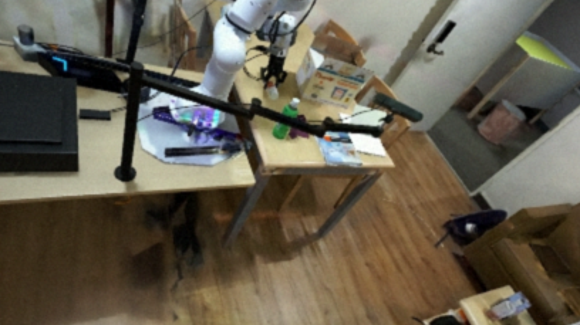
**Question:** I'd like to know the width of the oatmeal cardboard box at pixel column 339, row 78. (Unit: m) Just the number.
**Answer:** 0.35

